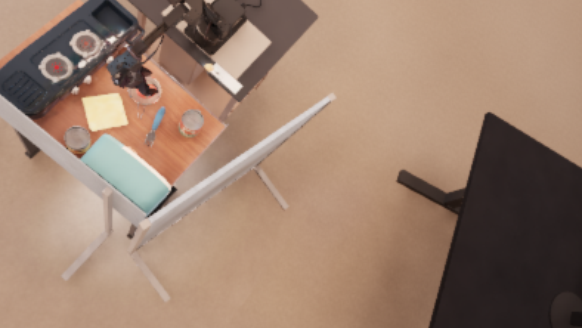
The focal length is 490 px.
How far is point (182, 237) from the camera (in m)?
2.153
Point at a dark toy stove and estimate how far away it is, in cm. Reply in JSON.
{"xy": [65, 50], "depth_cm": 141.4}
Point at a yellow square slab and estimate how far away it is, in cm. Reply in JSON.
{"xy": [96, 111], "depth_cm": 144.0}
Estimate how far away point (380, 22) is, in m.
2.833
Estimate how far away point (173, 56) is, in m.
2.002
